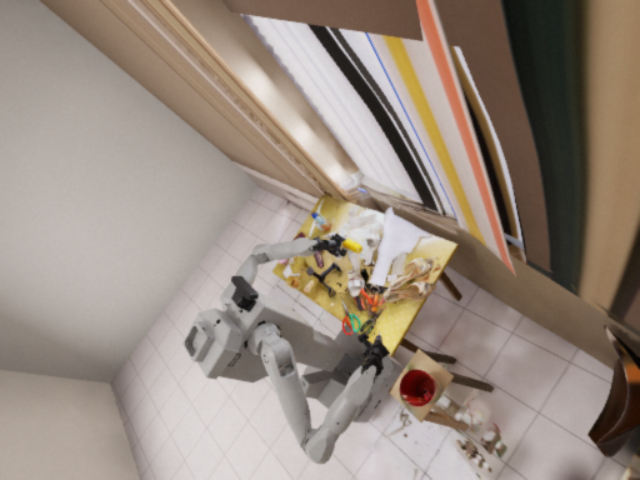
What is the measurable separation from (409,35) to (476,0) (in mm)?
225

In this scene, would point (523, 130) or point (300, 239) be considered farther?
point (300, 239)

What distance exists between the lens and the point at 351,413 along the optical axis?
144.1 centimetres

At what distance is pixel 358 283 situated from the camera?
6.643 ft

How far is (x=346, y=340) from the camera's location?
2.656m

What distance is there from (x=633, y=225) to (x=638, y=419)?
884mm

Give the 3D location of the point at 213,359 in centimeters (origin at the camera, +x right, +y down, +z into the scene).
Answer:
(-45.1, 50.4, 149.9)

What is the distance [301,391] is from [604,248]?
1212 millimetres

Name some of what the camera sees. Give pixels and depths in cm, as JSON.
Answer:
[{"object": "wooden stool", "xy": [443, 375], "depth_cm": 190.7}, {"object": "red container", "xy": [414, 393], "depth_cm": 192.1}, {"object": "white lining sheet", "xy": [405, 235], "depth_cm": 206.0}]

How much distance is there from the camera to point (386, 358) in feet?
8.010

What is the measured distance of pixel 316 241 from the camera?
1.940m

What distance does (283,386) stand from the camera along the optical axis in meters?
1.510

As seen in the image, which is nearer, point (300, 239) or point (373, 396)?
point (300, 239)

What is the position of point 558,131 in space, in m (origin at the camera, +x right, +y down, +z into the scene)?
(0.488, -0.222, 0.728)

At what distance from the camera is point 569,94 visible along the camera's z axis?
0.609 metres

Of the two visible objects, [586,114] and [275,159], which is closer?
[586,114]

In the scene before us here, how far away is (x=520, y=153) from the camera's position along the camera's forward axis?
927mm

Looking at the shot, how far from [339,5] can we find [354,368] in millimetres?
2153
